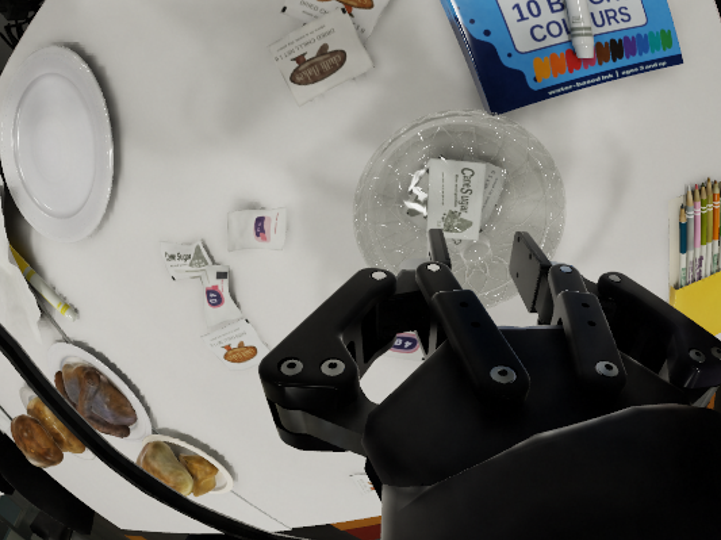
Depth estimate for the white crumpled napkin near x=0, y=252, please. Round it.

31 centimetres

Estimate the camera's range to the small pepper flake sachet near x=242, y=340. Round it.

33 centimetres

I want to know how far the white plate near x=56, y=359 is from the camera. Round it.

39 centimetres

distance from camera to point x=300, y=49? Round it.

21 centimetres

